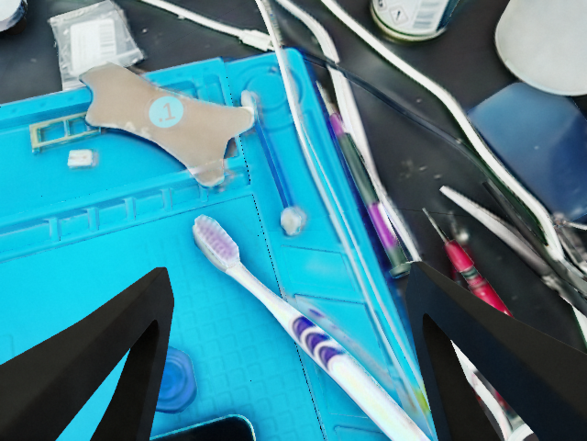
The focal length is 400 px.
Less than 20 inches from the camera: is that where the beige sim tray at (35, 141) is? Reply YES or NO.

YES.

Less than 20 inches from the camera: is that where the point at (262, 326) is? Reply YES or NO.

YES.

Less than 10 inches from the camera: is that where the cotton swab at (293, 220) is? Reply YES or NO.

YES.

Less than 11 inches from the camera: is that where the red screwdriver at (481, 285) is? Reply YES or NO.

YES.

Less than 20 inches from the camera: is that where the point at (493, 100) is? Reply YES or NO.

YES.

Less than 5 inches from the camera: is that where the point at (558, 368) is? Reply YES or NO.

YES.

